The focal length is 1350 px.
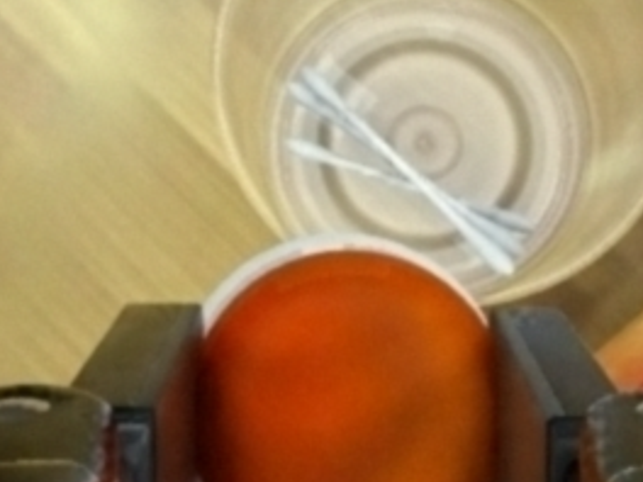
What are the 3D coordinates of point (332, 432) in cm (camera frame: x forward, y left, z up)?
(11.6, -0.1, -1.6)

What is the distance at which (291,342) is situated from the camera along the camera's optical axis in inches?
4.61

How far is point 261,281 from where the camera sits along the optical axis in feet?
0.398

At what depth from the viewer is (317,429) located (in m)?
0.116

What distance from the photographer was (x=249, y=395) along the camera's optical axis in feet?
0.383

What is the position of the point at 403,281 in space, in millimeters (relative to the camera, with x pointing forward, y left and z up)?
(119, -7, -4)

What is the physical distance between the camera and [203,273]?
345mm

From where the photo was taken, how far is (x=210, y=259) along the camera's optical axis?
0.345 metres

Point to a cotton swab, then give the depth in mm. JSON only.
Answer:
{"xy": [485, 251], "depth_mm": 296}

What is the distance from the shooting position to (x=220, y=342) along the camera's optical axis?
0.391ft

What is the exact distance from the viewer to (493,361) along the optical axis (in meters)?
0.120
